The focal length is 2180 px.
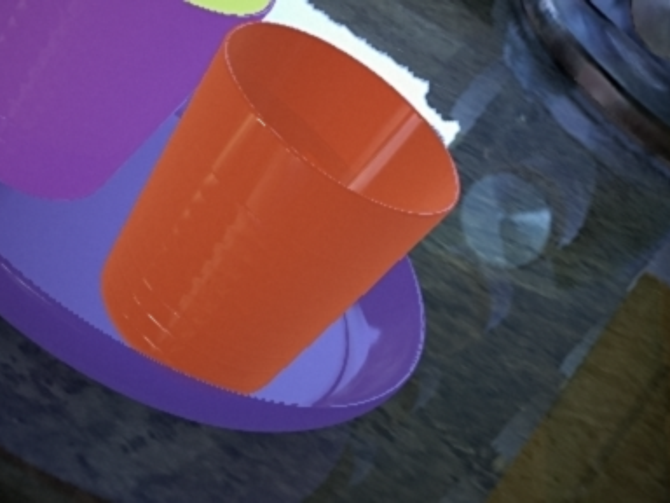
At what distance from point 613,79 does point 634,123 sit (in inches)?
0.83

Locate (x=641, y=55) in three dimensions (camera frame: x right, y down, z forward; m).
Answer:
(0.137, -0.088, 0.978)

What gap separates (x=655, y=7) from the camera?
0.920 metres

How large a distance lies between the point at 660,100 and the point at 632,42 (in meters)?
0.042

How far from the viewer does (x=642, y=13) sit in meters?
0.923

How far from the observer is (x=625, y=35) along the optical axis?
3.232 feet

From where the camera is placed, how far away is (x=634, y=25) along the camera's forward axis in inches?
36.46

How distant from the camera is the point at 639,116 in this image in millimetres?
942

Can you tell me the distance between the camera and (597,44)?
96.1 centimetres

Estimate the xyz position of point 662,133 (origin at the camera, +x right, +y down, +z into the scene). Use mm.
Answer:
(141, -51, 941)

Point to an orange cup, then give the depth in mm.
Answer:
[253, 196], 559 mm

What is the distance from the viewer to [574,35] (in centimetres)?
95.6

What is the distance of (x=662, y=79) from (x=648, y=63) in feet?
0.034

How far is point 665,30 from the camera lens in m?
0.920
